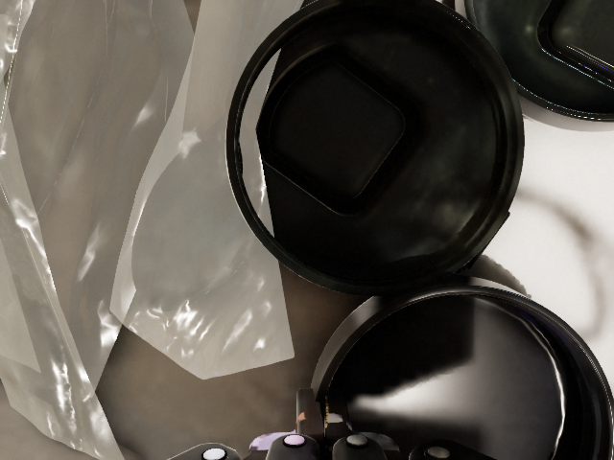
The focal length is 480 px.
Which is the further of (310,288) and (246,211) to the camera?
(310,288)

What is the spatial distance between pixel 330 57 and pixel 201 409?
0.137m

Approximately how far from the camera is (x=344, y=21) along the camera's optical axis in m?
0.159

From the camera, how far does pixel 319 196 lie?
171 millimetres

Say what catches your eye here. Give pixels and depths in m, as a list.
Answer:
- black lid [421,194]: 0.165 m

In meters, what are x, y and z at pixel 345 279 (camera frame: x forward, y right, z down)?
(0.159, 0.013, 0.017)

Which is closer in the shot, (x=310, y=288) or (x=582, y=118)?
(x=582, y=118)

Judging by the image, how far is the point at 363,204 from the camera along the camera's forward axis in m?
0.172

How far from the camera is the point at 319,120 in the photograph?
6.45 inches

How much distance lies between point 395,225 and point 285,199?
39 millimetres

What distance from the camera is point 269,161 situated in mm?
169

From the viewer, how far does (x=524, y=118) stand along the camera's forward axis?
17.5 cm

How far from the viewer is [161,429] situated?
178 mm

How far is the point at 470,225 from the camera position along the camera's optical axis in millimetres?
164

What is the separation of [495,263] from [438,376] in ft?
0.154

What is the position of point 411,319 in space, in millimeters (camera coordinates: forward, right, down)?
(164, 36, 31)

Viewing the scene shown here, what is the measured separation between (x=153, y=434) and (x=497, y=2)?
20.0cm
